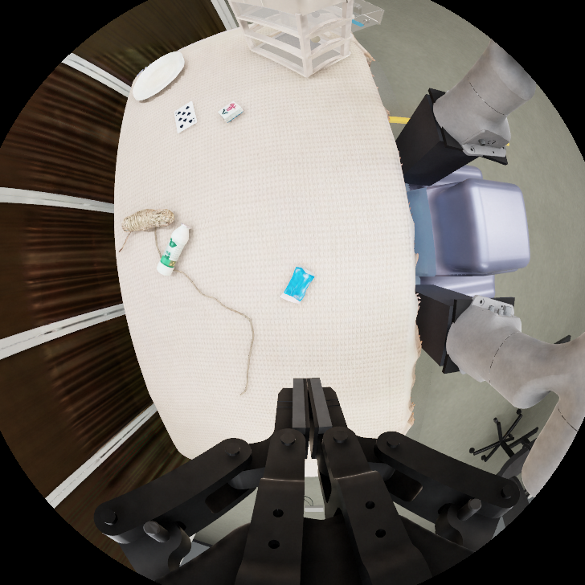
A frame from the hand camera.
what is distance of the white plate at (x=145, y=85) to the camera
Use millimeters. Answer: Looks like 359 millimetres.
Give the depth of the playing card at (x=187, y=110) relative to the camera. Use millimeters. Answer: It's about 369 millimetres away.
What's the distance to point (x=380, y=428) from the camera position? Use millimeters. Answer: About 447 millimetres from the camera.
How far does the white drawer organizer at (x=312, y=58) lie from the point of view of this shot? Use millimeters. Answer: Depth: 269 millimetres.
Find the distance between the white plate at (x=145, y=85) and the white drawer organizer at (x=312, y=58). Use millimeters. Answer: Straight line: 537 millimetres.
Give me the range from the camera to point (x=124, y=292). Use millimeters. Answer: It's roughly 474 millimetres from the lens.
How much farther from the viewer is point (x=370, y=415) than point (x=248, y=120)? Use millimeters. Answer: About 77 millimetres.
